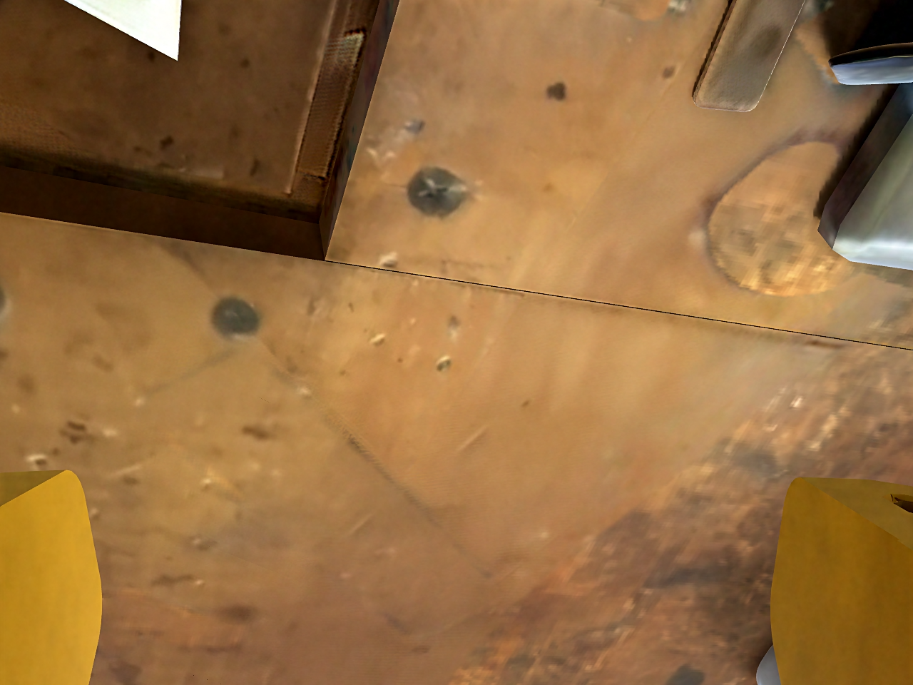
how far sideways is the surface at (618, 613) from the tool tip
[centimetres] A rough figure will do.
right 4cm
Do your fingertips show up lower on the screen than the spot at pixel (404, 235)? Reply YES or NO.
YES
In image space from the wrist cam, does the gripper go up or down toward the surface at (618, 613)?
down
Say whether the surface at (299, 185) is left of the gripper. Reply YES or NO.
YES
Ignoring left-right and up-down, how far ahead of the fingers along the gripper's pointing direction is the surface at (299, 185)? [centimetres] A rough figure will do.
9cm
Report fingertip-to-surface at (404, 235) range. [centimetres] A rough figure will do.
9cm
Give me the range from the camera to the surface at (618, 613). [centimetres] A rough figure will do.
24cm
